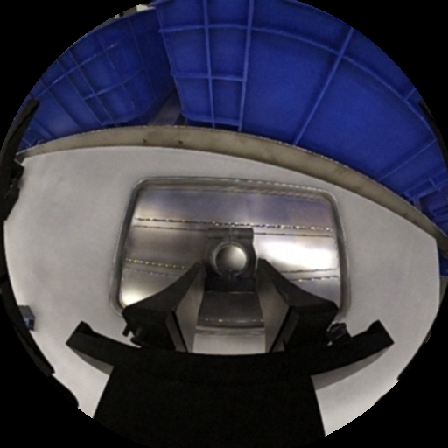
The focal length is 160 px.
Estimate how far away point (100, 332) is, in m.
0.107
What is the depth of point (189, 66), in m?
0.090
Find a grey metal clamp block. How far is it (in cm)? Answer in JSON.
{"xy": [237, 237], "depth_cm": 12.5}
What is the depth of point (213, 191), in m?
0.165
